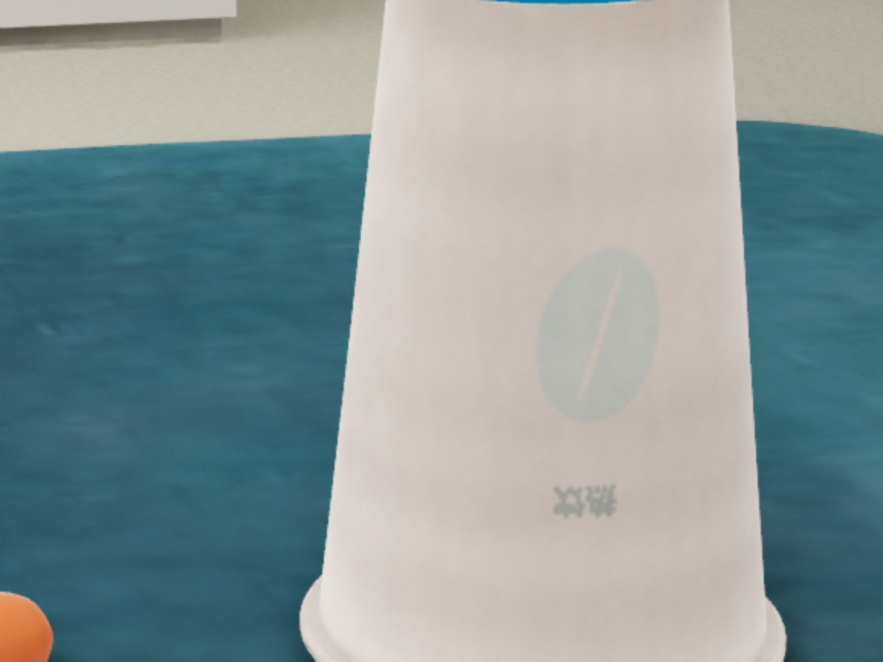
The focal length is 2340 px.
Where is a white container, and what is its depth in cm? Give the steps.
Position in the image: (624, 444)
Opposite edges: (353, 312), (747, 312)
Span in pixels = 747 − 353 = 394 px
Physical span ≈ 5.8 cm
Distance = focal length × physical span ÷ span in pixels = 2340 × 5.8 ÷ 394 = 34.4 cm
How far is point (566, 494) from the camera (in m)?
0.338
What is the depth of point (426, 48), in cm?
33.7
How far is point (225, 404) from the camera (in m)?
0.482
